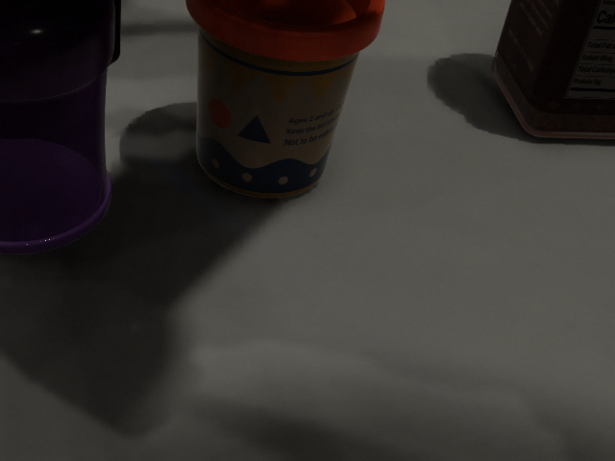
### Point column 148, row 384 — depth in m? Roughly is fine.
0.23

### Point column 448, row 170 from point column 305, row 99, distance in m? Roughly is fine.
0.07

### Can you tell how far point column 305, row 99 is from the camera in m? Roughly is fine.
0.26

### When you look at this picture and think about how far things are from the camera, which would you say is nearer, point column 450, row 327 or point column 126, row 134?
point column 450, row 327

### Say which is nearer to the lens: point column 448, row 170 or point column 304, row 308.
point column 304, row 308

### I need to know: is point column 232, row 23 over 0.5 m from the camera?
No.

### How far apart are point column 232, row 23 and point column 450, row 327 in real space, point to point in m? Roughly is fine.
0.09

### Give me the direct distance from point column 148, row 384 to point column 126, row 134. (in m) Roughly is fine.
0.09

